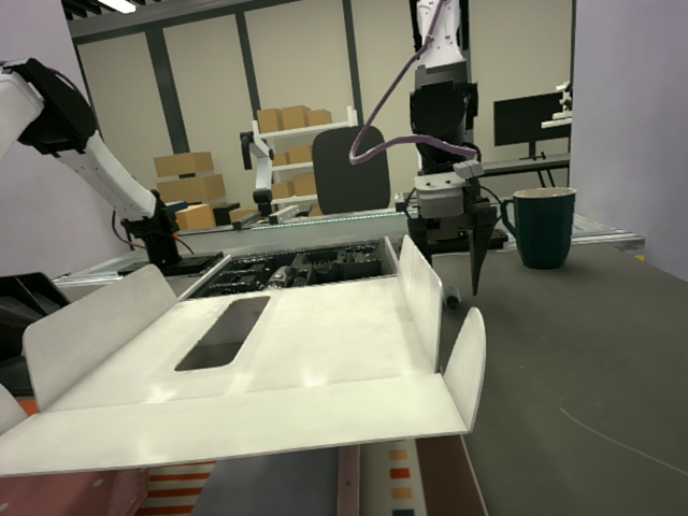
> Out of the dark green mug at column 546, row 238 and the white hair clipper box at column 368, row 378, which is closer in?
the white hair clipper box
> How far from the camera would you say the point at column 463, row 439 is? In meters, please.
0.270 m
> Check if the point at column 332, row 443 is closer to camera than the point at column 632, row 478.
yes
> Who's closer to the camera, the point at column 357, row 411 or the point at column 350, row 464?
the point at column 357, row 411
